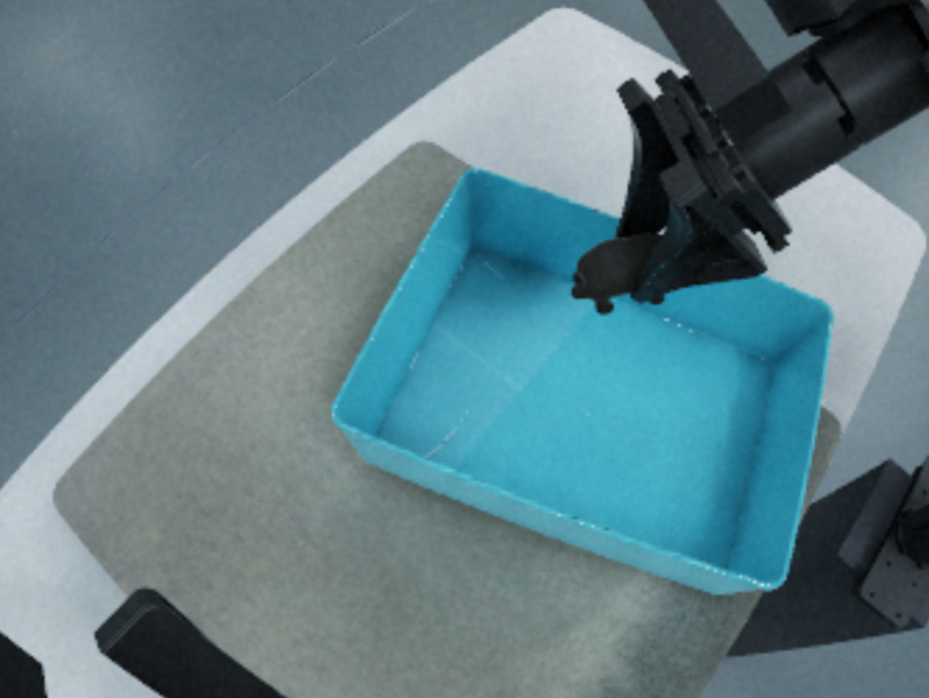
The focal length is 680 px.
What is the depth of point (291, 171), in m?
1.507
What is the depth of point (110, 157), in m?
1.458
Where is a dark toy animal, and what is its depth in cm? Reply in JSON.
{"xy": [601, 272], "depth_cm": 38.2}
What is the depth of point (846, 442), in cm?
139.2
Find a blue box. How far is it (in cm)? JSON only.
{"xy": [539, 422], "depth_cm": 53.9}
